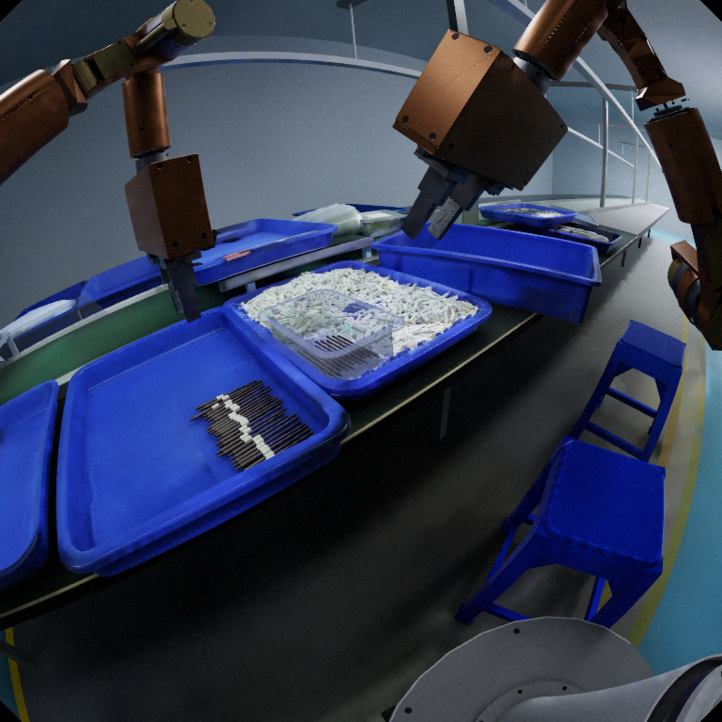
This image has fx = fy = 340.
What's the distance to the blue tray @ (x=328, y=384) from the camera position?
1. 8.8 inches
2. 22.9 inches
3. 14.2 inches
3.
How much distance separates the camera from the clear plastic box @ (x=296, y=321)?
1. 125.8 inches
2. 19.2 inches
3. 35.9 inches
4. 67.2 inches
2.
Work out how far the blue tray @ (x=328, y=384) is from the clear plastic box @ (x=296, y=321).
1. 3.0 inches
2. 0.6 inches
3. 6.4 inches
4. 1.4 inches
3.
What's the distance from my viewpoint to the spot at pixel (x=555, y=579)?
1. 30.4 inches
2. 51.6 inches
3. 18.0 inches
1.
the depth at the spot at pixel (x=144, y=516)?
1. 10.1 inches
2. 78.4 inches
3. 39.6 inches
4. 20.0 inches
1.
Which is farther from the spot the photo was taken from, the spot at pixel (x=91, y=621) or the spot at pixel (x=132, y=117)?
1. the spot at pixel (x=91, y=621)
2. the spot at pixel (x=132, y=117)
1.
Which is the closer of the two, the spot at pixel (x=223, y=655) or the spot at pixel (x=188, y=193)?
1. the spot at pixel (x=223, y=655)
2. the spot at pixel (x=188, y=193)
2.
